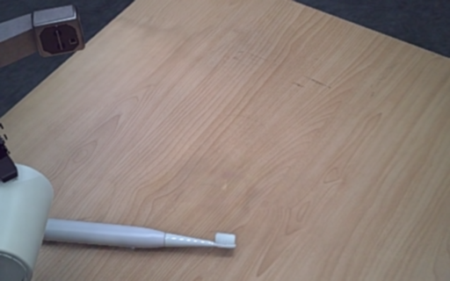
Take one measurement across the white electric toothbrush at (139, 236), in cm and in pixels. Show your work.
Physical size ≈ 2.2 cm
Opposite edges: (138, 247), (140, 227)
Size in the image = √((140 - 138)² + (247 - 227)²) = 20 px
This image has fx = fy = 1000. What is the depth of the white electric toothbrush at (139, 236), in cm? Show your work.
Distance = focal length × physical size / size in the image = 1000 × 2.2 / 20 = 110.0 cm
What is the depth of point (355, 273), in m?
1.11
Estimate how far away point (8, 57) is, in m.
1.00
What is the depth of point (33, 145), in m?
1.24
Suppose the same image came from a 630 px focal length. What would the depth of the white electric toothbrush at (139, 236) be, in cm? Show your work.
Distance = focal length × physical size / size in the image = 630 × 2.2 / 20 = 69.3 cm
